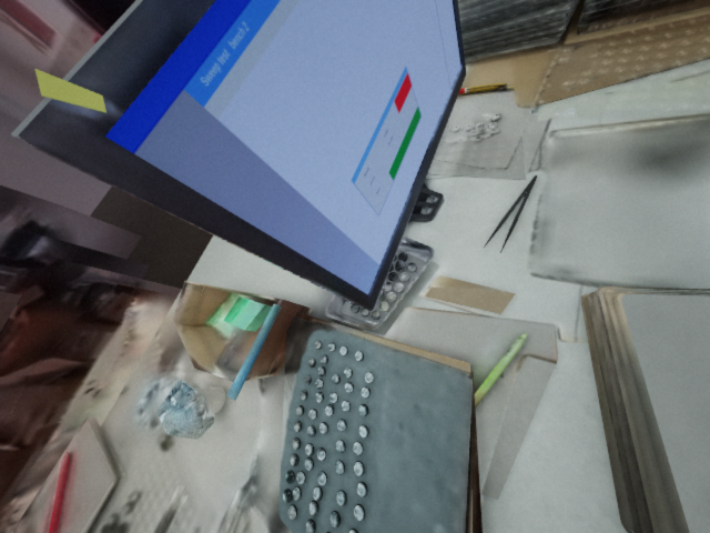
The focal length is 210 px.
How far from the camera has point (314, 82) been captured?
0.506 ft

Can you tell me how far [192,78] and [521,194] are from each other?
0.402 m

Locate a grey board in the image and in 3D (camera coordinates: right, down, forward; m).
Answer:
(414, 404), at (0.071, 0.165, 0.245)

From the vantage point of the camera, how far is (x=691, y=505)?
0.143 m

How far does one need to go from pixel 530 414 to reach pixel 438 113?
415 millimetres

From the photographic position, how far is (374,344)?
0.947ft

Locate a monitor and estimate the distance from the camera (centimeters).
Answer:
[357, 138], 19.8 centimeters

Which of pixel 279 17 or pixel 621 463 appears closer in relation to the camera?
pixel 279 17

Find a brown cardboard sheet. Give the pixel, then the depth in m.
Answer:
(656, 47), 0.320 m

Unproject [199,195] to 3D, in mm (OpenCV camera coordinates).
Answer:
(-86, -39, 114)

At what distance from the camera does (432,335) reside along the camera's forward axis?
0.300 meters

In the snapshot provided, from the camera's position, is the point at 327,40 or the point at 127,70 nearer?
the point at 127,70

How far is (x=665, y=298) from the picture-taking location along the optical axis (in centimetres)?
18.2

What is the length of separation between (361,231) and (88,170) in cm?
18.4

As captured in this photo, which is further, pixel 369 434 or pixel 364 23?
pixel 369 434

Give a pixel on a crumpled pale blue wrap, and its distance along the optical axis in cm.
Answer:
(184, 421), 33.6 cm

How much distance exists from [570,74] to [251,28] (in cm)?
53.8

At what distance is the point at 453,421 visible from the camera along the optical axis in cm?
22.5

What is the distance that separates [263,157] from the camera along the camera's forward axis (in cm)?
13.7

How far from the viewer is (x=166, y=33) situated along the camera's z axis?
9.4cm

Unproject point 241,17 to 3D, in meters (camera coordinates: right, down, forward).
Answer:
(-0.064, -0.139, 0.115)
